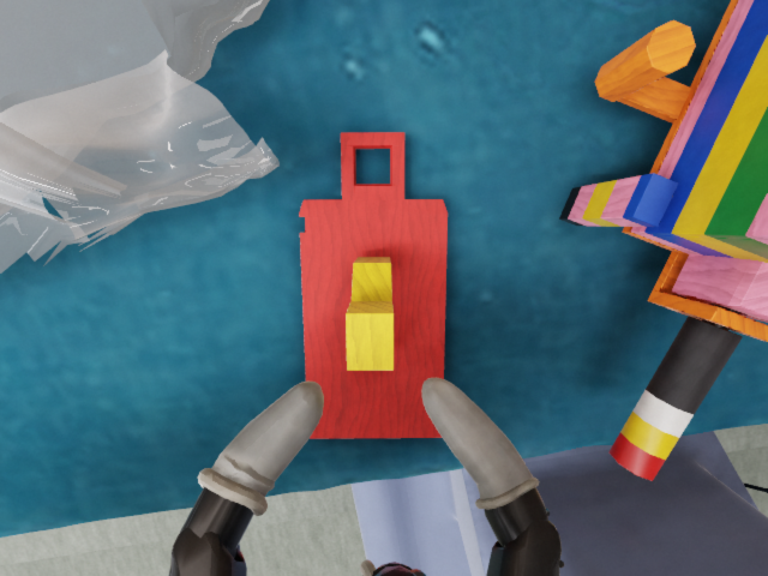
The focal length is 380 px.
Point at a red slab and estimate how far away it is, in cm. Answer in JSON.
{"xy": [385, 322], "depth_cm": 12.5}
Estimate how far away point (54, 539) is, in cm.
106.3
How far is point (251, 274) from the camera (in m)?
0.19
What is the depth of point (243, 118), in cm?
17.8
